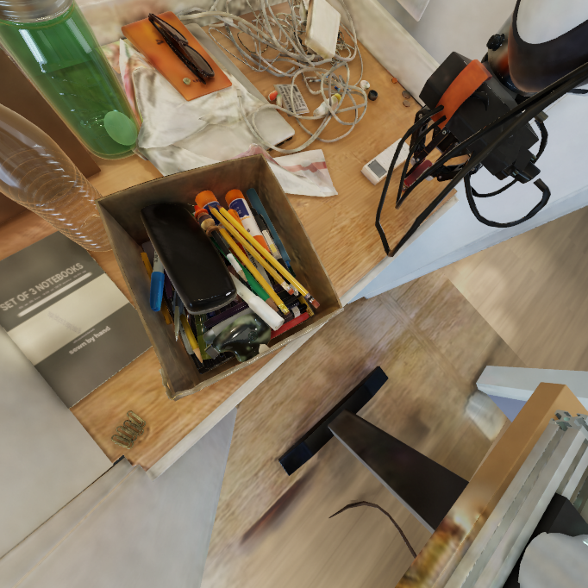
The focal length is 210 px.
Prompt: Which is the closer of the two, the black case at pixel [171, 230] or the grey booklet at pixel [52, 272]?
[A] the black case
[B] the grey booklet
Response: A

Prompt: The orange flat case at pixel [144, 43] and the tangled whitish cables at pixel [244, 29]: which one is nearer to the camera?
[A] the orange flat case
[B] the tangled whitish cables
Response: A

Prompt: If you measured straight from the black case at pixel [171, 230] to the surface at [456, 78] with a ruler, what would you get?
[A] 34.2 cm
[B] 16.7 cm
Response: A

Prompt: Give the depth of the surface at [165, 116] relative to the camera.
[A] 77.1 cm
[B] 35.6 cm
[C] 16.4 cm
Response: B

